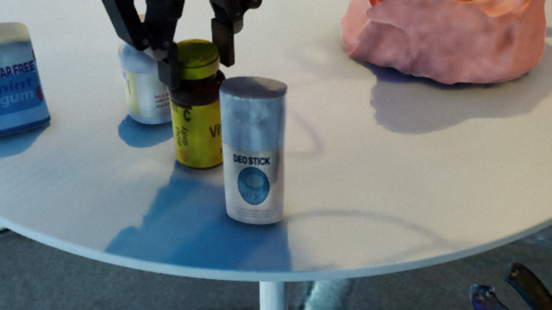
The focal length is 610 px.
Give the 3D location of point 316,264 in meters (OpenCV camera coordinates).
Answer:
(0.030, 0.081, 0.449)

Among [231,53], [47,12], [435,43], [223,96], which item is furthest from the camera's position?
[47,12]

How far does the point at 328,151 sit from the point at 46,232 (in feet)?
0.819

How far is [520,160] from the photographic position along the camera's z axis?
0.546m

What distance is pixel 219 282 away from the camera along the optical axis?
1782 mm

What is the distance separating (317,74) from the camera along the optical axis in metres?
0.665

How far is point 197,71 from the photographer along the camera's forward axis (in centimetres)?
47.3

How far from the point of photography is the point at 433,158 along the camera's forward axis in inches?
21.62

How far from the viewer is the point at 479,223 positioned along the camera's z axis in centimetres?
48.3

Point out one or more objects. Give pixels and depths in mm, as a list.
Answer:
- deodorant bottle [247, 181]: 454 mm

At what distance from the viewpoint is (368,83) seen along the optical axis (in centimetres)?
65.1

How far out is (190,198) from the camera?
507 millimetres

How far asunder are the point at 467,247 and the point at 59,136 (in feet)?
1.240

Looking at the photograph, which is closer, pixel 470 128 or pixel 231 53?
pixel 231 53

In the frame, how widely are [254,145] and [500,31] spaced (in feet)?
0.974

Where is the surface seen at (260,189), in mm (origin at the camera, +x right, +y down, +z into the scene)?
(-11, 26, 457)

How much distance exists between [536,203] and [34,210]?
41.1 cm

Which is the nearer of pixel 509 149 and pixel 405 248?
pixel 405 248
